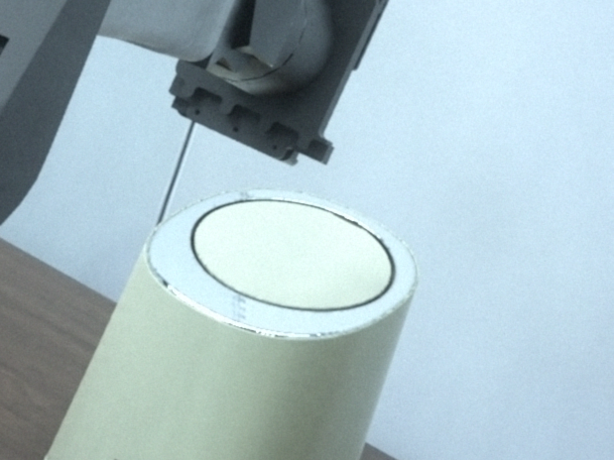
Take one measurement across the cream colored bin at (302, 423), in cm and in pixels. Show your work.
Physical span ≈ 14.0 cm
Edges: (112, 314), (377, 402)
Span in pixels = √((377 − 112)² + (402 − 314)²) = 279 px
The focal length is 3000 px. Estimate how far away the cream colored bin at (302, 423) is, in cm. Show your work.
Distance from the camera = focal length × physical span / span in pixels = 3000 × 14.0 / 279 = 150.5 cm
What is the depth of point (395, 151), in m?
1.763
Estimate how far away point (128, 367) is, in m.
1.463
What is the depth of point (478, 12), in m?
1.727
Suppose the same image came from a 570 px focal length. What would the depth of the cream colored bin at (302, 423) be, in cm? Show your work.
Distance from the camera = focal length × physical span / span in pixels = 570 × 14.0 / 279 = 28.6 cm
